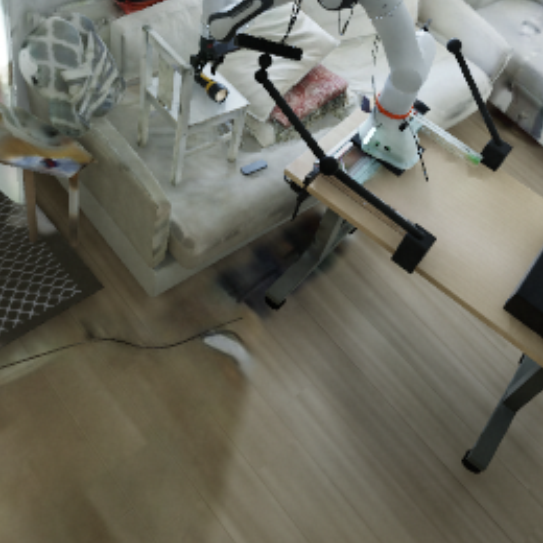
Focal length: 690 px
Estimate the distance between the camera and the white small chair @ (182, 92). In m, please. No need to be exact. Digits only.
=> 2.2
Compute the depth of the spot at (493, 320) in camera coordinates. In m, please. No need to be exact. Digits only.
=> 2.0
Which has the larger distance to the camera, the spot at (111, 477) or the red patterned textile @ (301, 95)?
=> red patterned textile @ (301, 95)
